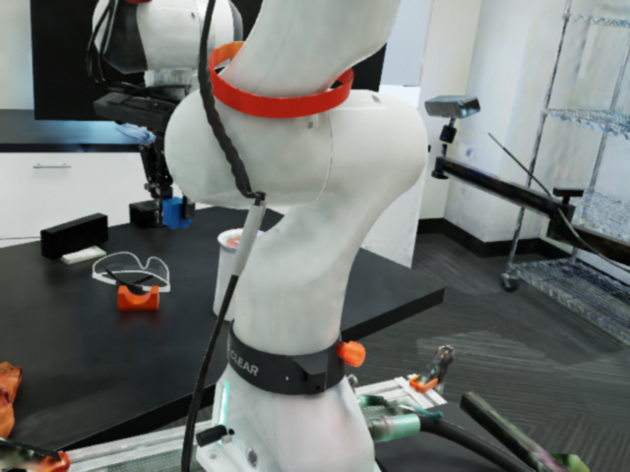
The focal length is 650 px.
1. How much is the width of the black box?
5.7 centimetres
2. Of the black box and the orange toy block at (151, 299), which one is farther from the camera?
The black box
3. I want to know how far the blue toy block at (169, 219) is from the camera.
99.7 centimetres
